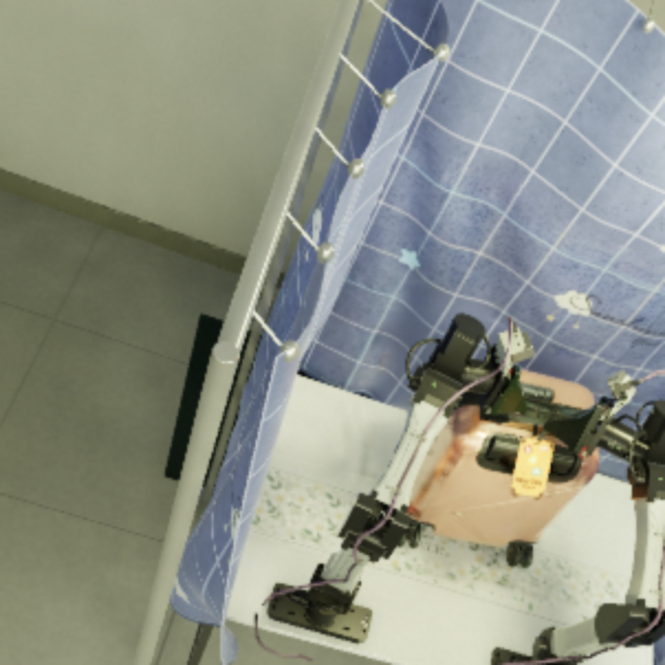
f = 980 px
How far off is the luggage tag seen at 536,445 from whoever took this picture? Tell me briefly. Looks like 174 cm.
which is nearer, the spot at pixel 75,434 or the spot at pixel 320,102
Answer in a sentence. The closer one is the spot at pixel 320,102.
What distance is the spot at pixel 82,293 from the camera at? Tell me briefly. Maybe 315 cm.
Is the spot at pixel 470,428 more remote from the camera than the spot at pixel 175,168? No
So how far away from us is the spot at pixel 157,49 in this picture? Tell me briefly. 282 cm, roughly.
